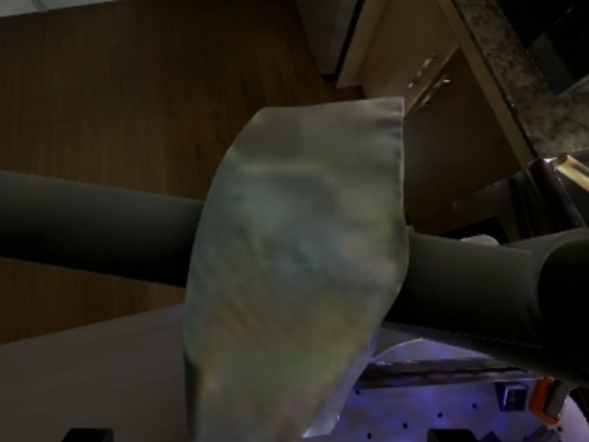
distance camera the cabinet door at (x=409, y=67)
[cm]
116
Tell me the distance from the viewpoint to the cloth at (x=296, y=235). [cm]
6
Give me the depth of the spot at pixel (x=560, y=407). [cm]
39
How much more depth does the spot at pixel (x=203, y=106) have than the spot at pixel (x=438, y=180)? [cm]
42
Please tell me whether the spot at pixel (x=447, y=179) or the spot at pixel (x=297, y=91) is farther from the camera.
spot at pixel (x=297, y=91)
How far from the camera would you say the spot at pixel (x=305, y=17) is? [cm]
159
